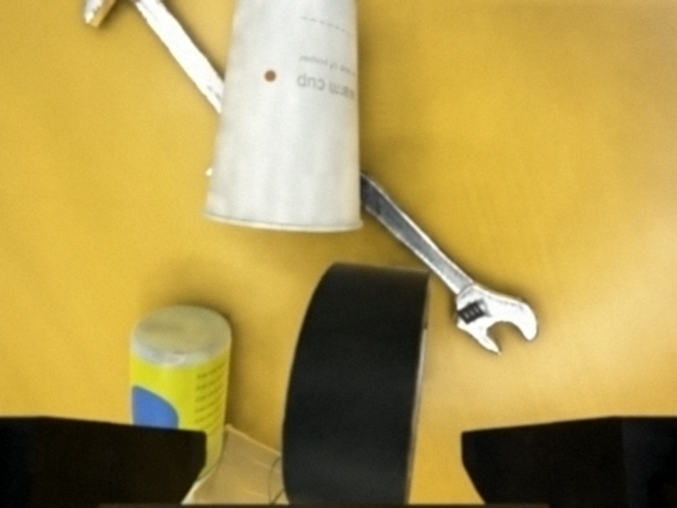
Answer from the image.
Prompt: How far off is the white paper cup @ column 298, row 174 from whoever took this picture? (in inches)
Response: 6.8

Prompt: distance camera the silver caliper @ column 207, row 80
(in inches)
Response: 9.6

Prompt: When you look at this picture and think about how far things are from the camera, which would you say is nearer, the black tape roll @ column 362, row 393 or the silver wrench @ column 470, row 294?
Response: black tape roll

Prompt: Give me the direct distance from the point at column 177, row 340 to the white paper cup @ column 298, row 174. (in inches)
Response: 6.0

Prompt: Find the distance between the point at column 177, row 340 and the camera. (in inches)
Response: 10.1

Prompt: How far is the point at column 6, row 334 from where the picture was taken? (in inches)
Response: 14.9

